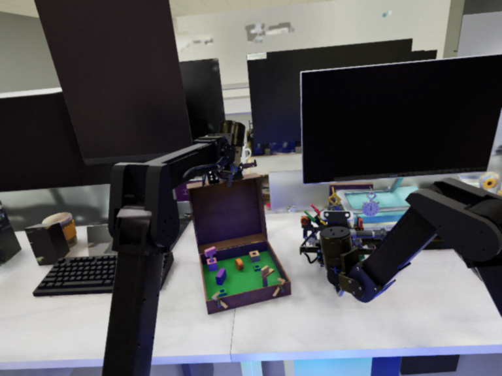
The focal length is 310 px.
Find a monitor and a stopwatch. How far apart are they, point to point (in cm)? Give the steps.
Monitor: at (416, 120), depth ≈ 86.4 cm
Stopwatch: at (368, 209), depth ≈ 82.1 cm
Offset in the image plane ≈ 28.6 cm
Depth offset = 86.4 - 82.1 = 4.3 cm
Straight-line distance = sqrt(offset in the image plane^2 + depth offset^2) = sqrt(28.6^2 + 4.3^2) = 28.9 cm
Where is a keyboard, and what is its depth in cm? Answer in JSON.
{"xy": [72, 280], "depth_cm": 87.7}
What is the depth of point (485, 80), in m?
0.82
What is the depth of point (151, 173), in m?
0.43
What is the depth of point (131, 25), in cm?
86.0
